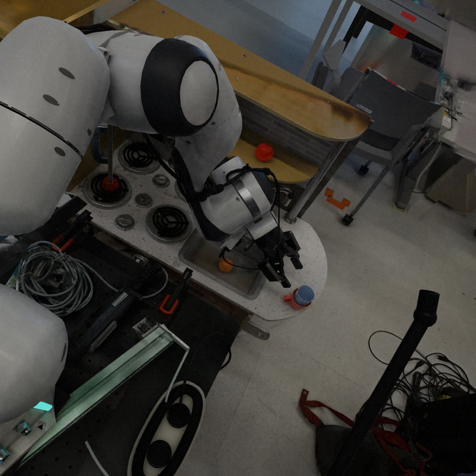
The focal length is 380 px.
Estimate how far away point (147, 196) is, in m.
1.10
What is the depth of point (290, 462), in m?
1.36
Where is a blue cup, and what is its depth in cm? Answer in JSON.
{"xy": [302, 296], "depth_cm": 105.6}
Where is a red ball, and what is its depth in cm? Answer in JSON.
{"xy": [262, 153], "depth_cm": 95.2}
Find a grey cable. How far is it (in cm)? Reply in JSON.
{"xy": [70, 268], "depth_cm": 75.1}
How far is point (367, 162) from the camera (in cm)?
227.2
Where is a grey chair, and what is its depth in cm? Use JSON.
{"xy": [366, 93], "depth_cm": 147.6}
